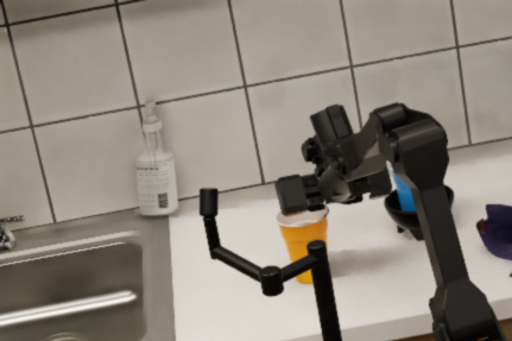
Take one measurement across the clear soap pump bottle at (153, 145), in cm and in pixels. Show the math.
Physical size ≈ 22.2 cm
Opposite edges: (149, 99), (159, 214)
Size in the image = √((159 - 149)² + (214 - 99)²) = 115 px
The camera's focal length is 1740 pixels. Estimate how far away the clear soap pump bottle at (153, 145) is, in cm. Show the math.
Distance = focal length · physical size / size in the image = 1740 · 22.2 / 115 = 335.9 cm
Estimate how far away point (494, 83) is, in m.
3.295
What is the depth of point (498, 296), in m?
2.773
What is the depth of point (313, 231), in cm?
286.5
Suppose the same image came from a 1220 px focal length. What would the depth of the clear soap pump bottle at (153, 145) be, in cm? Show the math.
Distance = focal length · physical size / size in the image = 1220 · 22.2 / 115 = 235.5 cm
